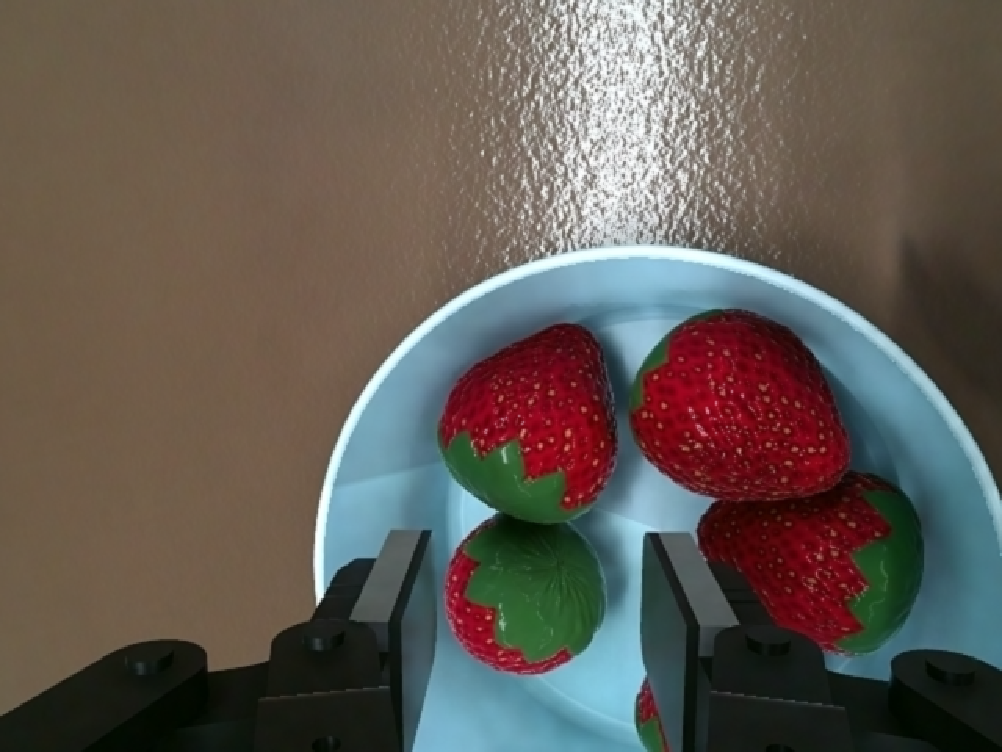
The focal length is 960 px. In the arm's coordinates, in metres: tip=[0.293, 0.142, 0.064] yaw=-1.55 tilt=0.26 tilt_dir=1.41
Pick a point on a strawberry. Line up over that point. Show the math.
Strawberry: pixel (514, 583)
Going straight down, the gripper lands at: (604, 507)
Gap right in the picture ≈ -0.012 m
Gap up in the picture ≈ -0.008 m
Picture right, in the arm's axes = (cos(yaw), sin(yaw)) = (cos(-1.55), sin(-1.55)) = (0.021, -1.000)
Picture up, in the arm's axes = (-sin(yaw), cos(yaw)) = (1.000, 0.021)
Move = gap right * picture right + gap up * picture up = -0.012 * (0.021, -1.000) + (-0.008) * (1.000, 0.021) = (-0.008, 0.012) m
Target = tip + move = (0.293, 0.142) + (-0.008, 0.012) = (0.285, 0.154) m
Length of the move = sqrt((-0.008)^2 + 0.012^2) = 0.014 m
Lined up already (within 0.02 m)? 0.014 < 0.02, so yes
